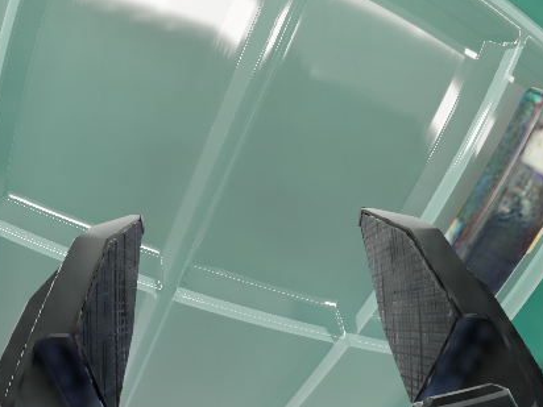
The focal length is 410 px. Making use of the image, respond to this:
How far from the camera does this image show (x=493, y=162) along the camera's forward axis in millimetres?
162

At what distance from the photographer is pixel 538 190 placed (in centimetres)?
16.1

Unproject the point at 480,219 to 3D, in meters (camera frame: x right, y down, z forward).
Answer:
(0.090, 0.008, 0.163)

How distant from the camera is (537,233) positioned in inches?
6.78

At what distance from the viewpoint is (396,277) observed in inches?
3.38

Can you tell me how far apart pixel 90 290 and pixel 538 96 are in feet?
0.57

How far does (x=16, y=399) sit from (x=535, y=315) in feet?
0.92

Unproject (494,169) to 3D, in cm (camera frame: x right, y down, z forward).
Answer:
(9.6, -1.3, 16.0)

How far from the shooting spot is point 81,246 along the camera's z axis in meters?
0.07

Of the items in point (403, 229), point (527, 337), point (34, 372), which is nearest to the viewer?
point (34, 372)

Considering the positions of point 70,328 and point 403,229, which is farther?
point 403,229

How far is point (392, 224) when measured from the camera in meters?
0.09

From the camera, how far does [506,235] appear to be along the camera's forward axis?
171mm

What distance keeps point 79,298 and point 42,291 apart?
0.01 metres

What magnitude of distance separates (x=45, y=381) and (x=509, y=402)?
0.06 metres

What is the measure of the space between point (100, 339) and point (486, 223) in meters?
0.16

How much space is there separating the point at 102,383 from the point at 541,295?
0.26 metres

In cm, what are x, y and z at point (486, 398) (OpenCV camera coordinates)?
(1.9, 1.7, 3.0)

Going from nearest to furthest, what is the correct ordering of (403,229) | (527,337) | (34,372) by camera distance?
(34,372) < (403,229) < (527,337)

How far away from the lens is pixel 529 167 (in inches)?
6.10

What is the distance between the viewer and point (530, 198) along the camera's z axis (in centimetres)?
16.2

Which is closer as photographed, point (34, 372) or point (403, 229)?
point (34, 372)
